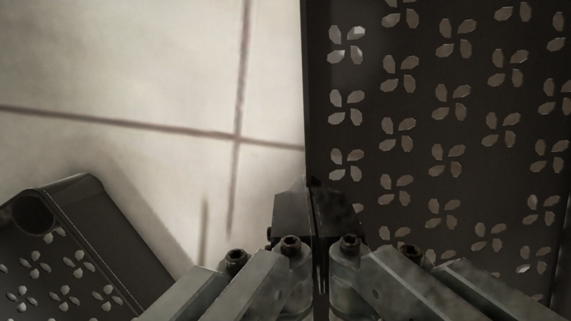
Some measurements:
Q1. Compute the depth difference, the point at [5, 295] minus the black tray located at [504, 194]. Reply in plain English.
A1. Depth difference is 1.6 inches.

Q2. Estimate the true distance between the black tray located at [504, 194] and the point at [341, 14]. Reply in plain English.
A2. They're about 4.8 inches apart.

Q3. please estimate depth for the point at [439, 140]
Reply in plain English.
A3. It's 5.6 inches away.

Q4. Of the point at [550, 293] and the point at [341, 14], which one is farther from the camera? Reply in plain English.
A4. Probably the point at [550, 293].

Q5. depth check: the point at [56, 236] vs the point at [284, 298], which is farther
Reply in plain English.
A5. I think the point at [56, 236].

Q6. what is distance of the point at [97, 307] to the camera
Reply in plain English.
A6. Its depth is about 7.4 inches.

